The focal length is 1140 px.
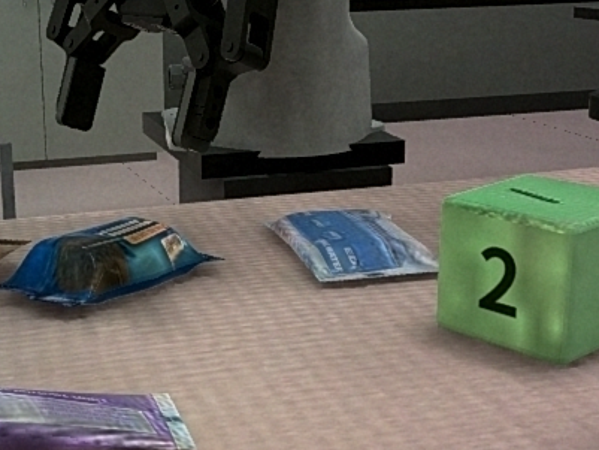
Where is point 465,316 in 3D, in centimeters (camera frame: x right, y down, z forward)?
(7.8, 4.3, 54.7)

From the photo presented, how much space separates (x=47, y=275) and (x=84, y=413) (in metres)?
0.172

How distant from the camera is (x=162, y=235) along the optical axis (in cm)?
62.6

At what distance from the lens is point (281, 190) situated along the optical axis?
0.889 metres

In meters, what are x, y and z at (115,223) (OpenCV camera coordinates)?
(-0.103, -0.001, 0.635)

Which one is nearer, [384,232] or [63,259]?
[63,259]

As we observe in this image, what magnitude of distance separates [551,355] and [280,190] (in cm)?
40.3

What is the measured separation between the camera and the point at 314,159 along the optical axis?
0.903 meters

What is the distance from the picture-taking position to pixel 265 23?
565mm

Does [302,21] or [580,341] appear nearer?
[580,341]

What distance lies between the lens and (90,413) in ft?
1.420

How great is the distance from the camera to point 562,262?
50.3cm

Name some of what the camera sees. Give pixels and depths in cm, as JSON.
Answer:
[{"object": "blue snack pack", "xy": [112, 257], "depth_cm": 59.5}, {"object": "green cube", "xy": [507, 251], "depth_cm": 52.3}]

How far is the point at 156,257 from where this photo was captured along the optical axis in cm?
61.2

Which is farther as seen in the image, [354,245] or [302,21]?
[302,21]

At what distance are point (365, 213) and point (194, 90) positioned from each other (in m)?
0.185

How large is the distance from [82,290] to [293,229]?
157 mm

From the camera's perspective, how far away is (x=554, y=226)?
0.503m
